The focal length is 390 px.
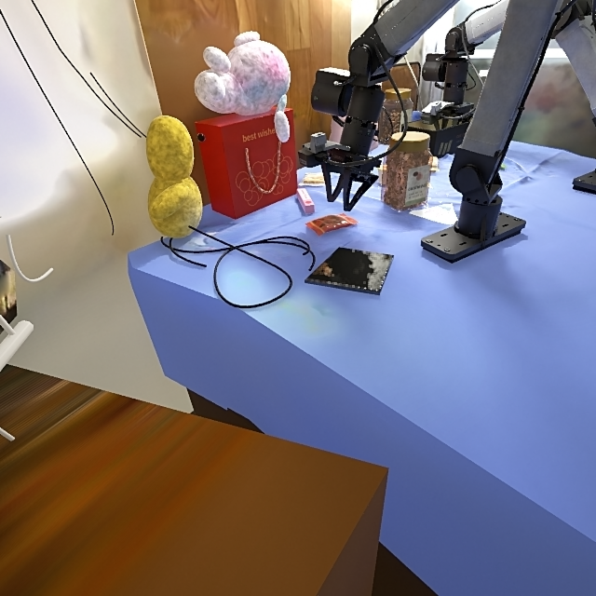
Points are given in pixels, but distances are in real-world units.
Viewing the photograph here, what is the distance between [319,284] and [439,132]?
2.317ft

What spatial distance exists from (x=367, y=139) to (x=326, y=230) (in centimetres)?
17.5

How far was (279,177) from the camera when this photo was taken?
0.868 meters

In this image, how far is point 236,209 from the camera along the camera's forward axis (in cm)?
81.4

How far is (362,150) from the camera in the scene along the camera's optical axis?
0.686 metres

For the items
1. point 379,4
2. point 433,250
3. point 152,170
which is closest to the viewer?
point 433,250

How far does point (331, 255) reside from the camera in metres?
0.658

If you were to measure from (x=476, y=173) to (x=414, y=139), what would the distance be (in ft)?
0.652

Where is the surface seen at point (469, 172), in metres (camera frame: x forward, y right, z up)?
(0.588, 0.262, 0.191)

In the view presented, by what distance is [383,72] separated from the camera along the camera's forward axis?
2.117 feet

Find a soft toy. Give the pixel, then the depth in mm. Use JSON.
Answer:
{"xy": [169, 165], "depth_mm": 676}

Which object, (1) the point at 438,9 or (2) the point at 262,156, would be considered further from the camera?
(2) the point at 262,156

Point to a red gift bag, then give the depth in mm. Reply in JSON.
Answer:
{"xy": [223, 187], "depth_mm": 798}

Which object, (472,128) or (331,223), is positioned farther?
(331,223)

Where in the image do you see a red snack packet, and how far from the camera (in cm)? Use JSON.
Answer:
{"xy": [331, 224], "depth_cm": 75.2}

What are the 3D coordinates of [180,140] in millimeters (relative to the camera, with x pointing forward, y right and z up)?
(670, -204, 274)

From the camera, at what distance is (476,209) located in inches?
24.61

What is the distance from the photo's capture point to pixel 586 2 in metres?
0.801

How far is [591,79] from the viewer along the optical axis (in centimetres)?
80.9

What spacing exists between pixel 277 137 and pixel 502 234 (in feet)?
1.591
